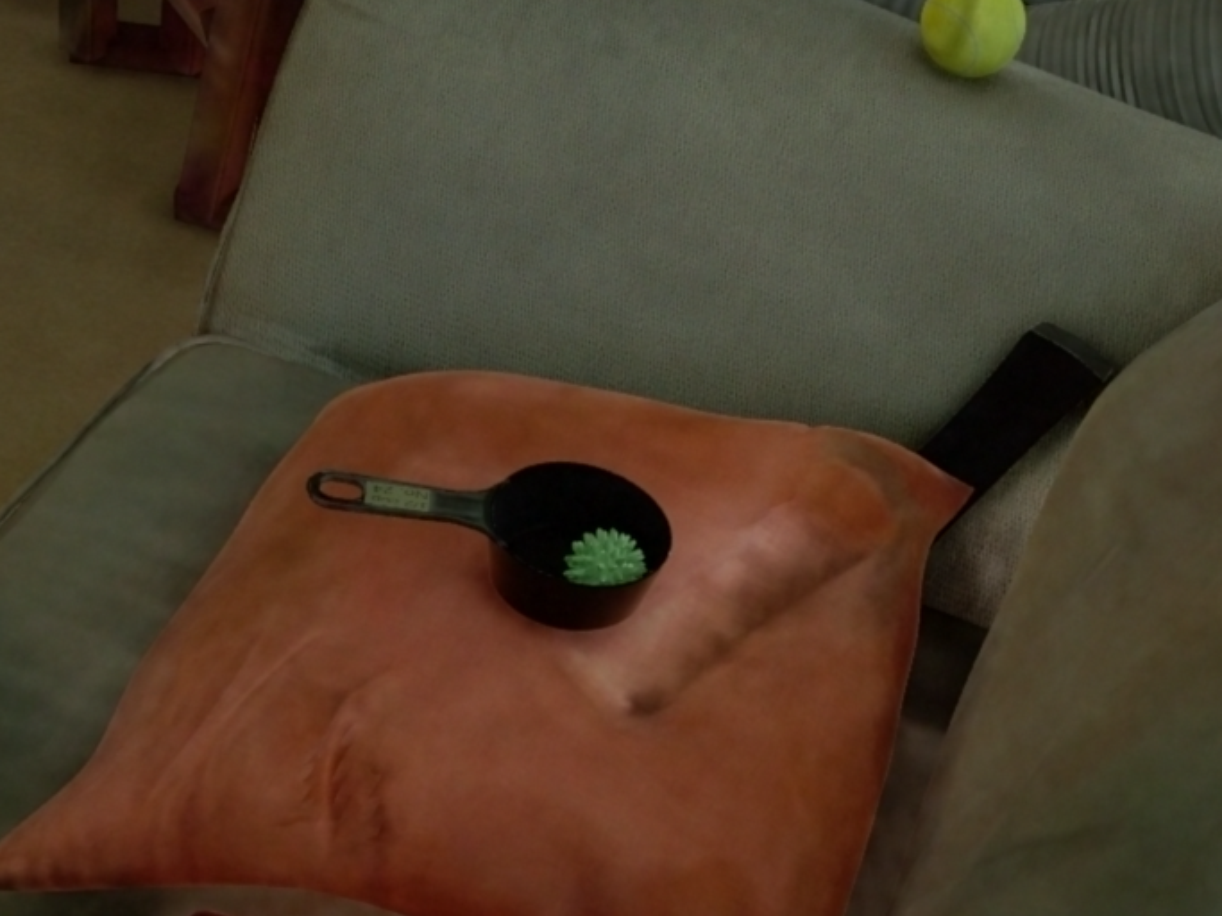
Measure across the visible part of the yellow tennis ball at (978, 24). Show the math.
Real span ≈ 6.3 cm
Endpoints: (921, 24), (1025, 24)
Span in the image = 1025 - 921 = 104 px
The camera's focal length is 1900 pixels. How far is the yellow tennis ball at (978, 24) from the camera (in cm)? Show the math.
Distance = focal length * real span / span in the image = 1900 * 6.3 / 104 = 115.1 cm
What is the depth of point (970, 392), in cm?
114.4
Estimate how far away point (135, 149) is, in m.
2.16
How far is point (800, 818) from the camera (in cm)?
87.2
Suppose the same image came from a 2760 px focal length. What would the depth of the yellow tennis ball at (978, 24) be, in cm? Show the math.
Distance = focal length * real span / span in the image = 2760 * 6.3 / 104 = 167.2 cm
